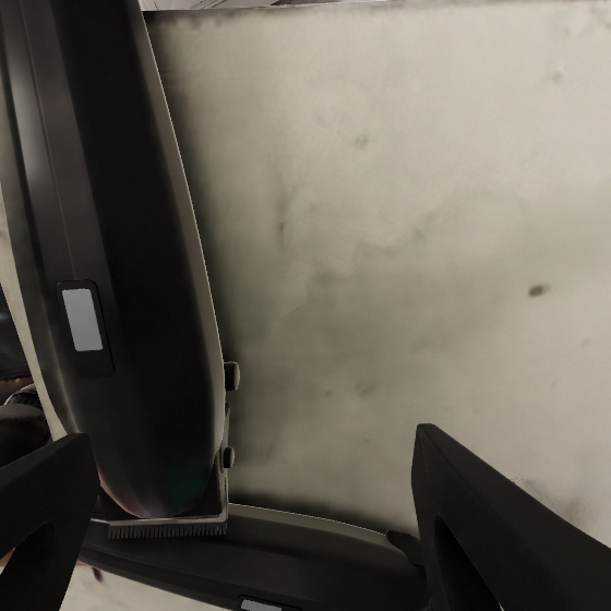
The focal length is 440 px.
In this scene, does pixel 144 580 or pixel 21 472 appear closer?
pixel 21 472

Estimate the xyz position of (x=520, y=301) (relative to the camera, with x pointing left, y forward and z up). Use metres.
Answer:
(-0.076, 0.153, 0.002)

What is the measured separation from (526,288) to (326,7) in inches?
4.31

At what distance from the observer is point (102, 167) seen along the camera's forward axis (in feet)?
0.32

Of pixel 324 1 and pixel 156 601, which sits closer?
pixel 156 601

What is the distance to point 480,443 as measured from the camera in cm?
18.0

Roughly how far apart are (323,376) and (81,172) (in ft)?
0.35

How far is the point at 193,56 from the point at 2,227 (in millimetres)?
85

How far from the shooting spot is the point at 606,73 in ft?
0.40

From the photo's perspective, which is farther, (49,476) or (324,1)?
(324,1)

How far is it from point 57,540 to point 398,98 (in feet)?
0.43

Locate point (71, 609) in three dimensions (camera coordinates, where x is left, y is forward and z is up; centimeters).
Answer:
(12.0, 23.0, -15.6)

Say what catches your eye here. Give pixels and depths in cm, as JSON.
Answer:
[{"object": "black clipper", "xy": [67, 75], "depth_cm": 9.1}]

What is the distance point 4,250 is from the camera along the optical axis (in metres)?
0.15

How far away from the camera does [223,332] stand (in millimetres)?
160

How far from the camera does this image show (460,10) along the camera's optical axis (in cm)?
11.6

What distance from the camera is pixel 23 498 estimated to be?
0.209 feet

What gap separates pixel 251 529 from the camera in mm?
176
